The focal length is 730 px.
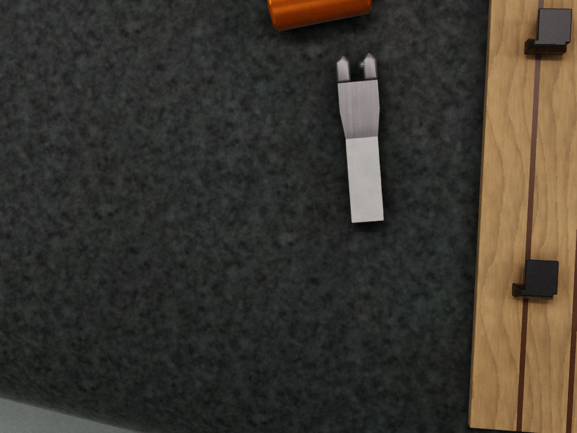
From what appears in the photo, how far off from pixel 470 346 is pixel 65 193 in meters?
0.143

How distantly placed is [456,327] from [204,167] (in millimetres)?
96

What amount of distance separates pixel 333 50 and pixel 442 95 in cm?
3.8

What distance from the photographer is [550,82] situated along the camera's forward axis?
222 millimetres

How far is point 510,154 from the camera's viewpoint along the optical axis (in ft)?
0.733

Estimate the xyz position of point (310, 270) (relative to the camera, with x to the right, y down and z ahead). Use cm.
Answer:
(0.7, 1.8, 23.7)

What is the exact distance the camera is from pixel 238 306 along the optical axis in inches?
9.43

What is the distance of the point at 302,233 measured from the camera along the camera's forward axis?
0.237m

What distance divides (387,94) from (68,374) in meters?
0.145

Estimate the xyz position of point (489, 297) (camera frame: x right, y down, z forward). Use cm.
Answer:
(6.2, 2.5, 22.5)

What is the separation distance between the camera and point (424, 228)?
0.762 feet

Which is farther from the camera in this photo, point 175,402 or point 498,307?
point 175,402

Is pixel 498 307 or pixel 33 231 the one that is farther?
pixel 33 231

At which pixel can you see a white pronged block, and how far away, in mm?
(358, 108), 227 mm

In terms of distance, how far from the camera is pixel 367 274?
235 mm

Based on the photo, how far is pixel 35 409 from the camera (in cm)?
107.3

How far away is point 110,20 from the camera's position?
24.3cm

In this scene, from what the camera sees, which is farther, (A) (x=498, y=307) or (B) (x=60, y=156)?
(B) (x=60, y=156)
